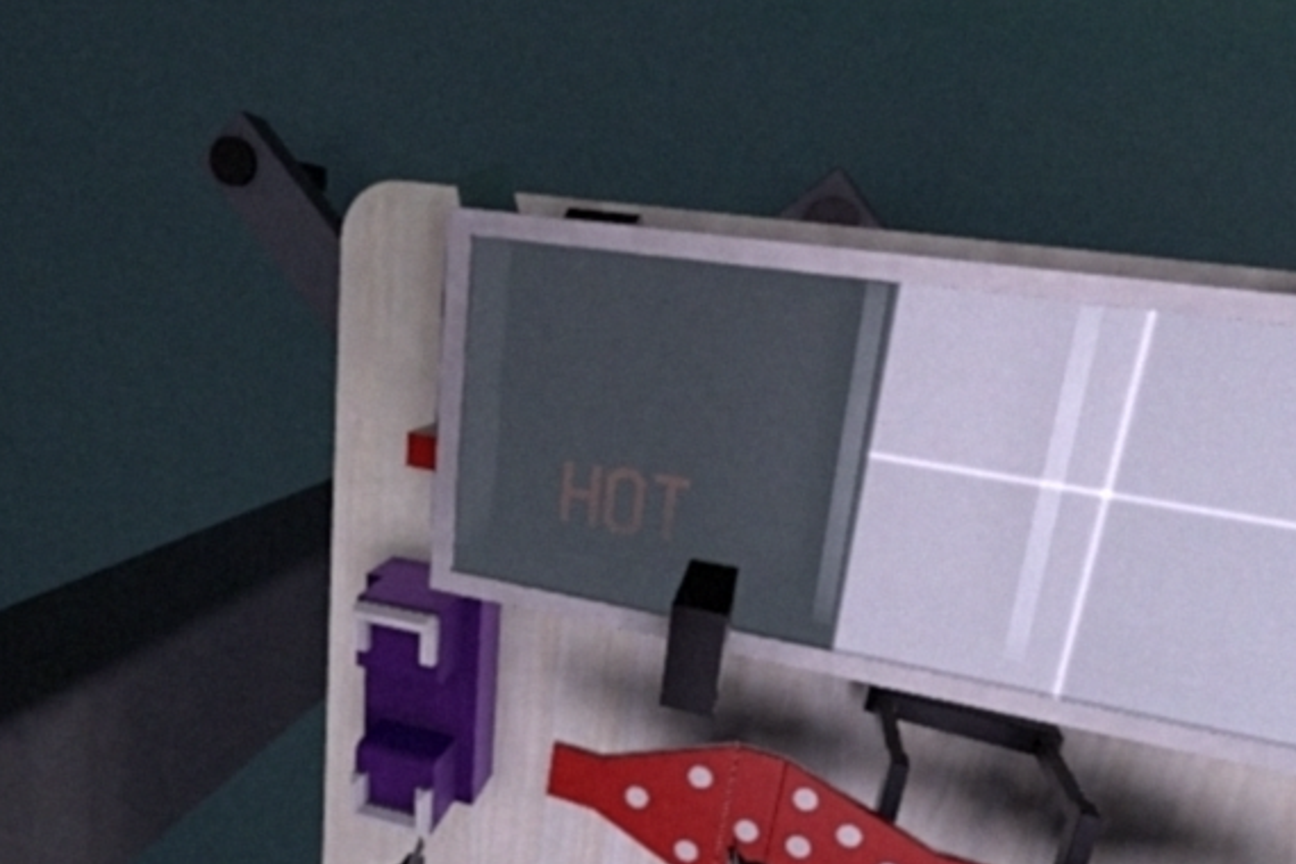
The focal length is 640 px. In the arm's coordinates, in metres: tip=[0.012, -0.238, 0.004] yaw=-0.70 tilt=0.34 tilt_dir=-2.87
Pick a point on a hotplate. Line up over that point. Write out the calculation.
Hotplate: at (1156, 542)
Spot straight below the gripper: (657, 629)
Gap right in the image ≈ 0.126 m
Gap up in the image ≈ 0.035 m
Image right, in the arm's axes = (cos(yaw), sin(yaw)) = (cos(-0.70), sin(-0.70)) = (0.765, -0.644)
Image up, in the arm's axes = (-sin(yaw), cos(yaw)) = (0.644, 0.765)
Move = gap right × image right + gap up × image up = 0.126 × (0.765, -0.644) + 0.035 × (0.644, 0.765) = (0.119, -0.054) m
Goal = tip + move = (0.012, -0.238) + (0.119, -0.054) = (0.131, -0.292) m
Distance to move = √(0.119² + (-0.054)²) = 0.131 m
Already lined up (within 0.02 m)? 0.131 ≥ 0.02, so no
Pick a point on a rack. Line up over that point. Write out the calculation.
Rack: at (994, 730)
Spot straight below the gripper: (657, 629)
Gap right in the image ≈ 0.109 m
Gap up in the image ≈ -0.055 m
Image right, in the arm's axes = (cos(yaw), sin(yaw)) = (cos(-0.70), sin(-0.70)) = (0.765, -0.644)
Image up, in the arm's axes = (-sin(yaw), cos(yaw)) = (0.644, 0.765)
Move = gap right × image right + gap up × image up = 0.109 × (0.765, -0.644) + (-0.055) × (0.644, 0.765) = (0.048, -0.112) m
Goal = tip + move = (0.012, -0.238) + (0.048, -0.112) = (0.060, -0.350) m
Distance to move = √(0.048² + (-0.112)²) = 0.122 m
Already lined up (within 0.02 m)? 0.122 ≥ 0.02, so no
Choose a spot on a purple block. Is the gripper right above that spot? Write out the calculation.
Purple block: at (455, 642)
Spot straight below the gripper: (657, 629)
Gap right in the image ≈ -0.087 m
Gap up in the image ≈ -0.034 m
Image right, in the arm's axes = (cos(yaw), sin(yaw)) = (cos(-0.70), sin(-0.70)) = (0.765, -0.644)
Image up, in the arm's axes = (-sin(yaw), cos(yaw)) = (0.644, 0.765)
Move = gap right × image right + gap up × image up = -0.087 × (0.765, -0.644) + (-0.034) × (0.644, 0.765) = (-0.088, 0.030) m
Goal = tip + move = (0.012, -0.238) + (-0.088, 0.030) = (-0.076, -0.208) m
Distance to move = √((-0.088)² + 0.030²) = 0.093 m
Lined up (within 0.02 m)? 0.093 ≥ 0.02, so no
